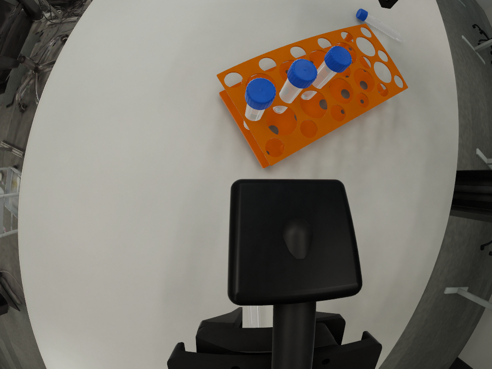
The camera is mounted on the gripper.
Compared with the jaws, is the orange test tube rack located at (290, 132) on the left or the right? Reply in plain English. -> I'm going with right.
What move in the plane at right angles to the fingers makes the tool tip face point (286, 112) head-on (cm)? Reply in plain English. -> 3.1 cm to the right and 20.2 cm up should do it.
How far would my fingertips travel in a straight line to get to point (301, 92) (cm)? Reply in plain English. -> roughly 20.9 cm
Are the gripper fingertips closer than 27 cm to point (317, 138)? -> Yes
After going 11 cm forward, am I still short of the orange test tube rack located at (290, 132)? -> No
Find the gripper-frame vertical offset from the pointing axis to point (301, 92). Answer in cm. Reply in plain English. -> The TCP, moving up or down in the gripper's frame to center on point (301, 92), needs to go 20.5 cm up.
